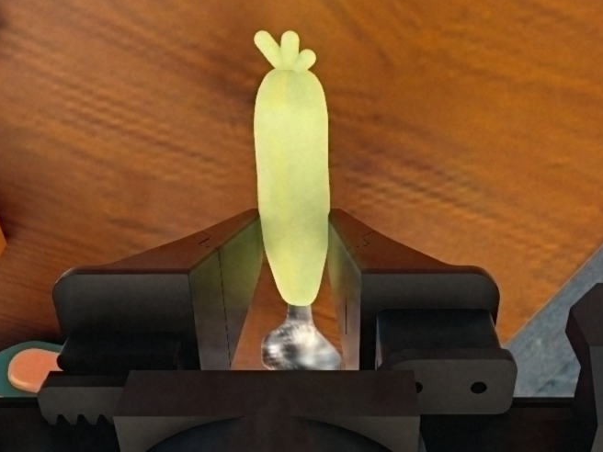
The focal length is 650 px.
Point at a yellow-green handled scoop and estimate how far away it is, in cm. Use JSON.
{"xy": [297, 262], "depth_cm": 20.3}
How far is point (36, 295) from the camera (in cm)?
28.4
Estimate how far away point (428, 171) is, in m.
0.241
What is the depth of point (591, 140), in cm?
23.2
